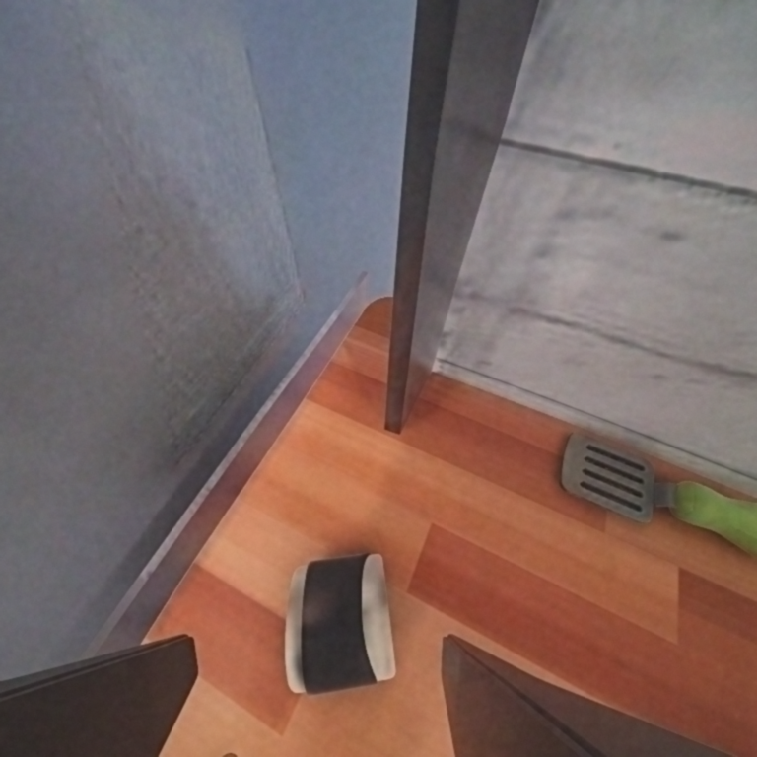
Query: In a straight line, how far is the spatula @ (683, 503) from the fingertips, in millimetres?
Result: approx. 162 millimetres
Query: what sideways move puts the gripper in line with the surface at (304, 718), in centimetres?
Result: 1.3 centimetres to the left
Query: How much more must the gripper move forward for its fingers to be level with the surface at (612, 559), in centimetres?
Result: approx. 6.2 centimetres
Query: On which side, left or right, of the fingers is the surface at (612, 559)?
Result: right
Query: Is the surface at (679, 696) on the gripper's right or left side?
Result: right
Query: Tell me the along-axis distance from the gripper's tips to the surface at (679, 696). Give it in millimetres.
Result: approx. 33 millimetres
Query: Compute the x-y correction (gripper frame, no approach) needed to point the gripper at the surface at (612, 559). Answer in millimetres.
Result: 117 millimetres to the right, then 29 millimetres down
